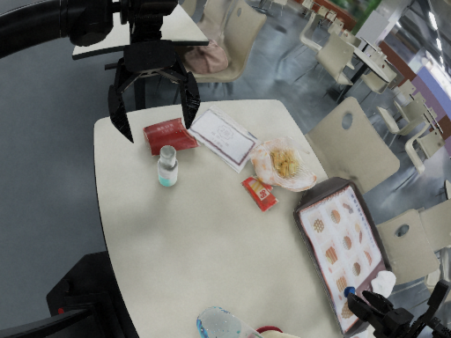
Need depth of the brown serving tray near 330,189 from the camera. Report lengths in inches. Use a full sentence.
The brown serving tray near 330,189 has a depth from the camera of 19.2 inches.
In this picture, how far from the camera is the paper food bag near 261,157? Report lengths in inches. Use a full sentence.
From the look of it, the paper food bag near 261,157 is 17.0 inches from the camera.
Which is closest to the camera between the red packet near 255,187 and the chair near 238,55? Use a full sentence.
Of the red packet near 255,187 and the chair near 238,55, the one in front from the camera's view is the red packet.
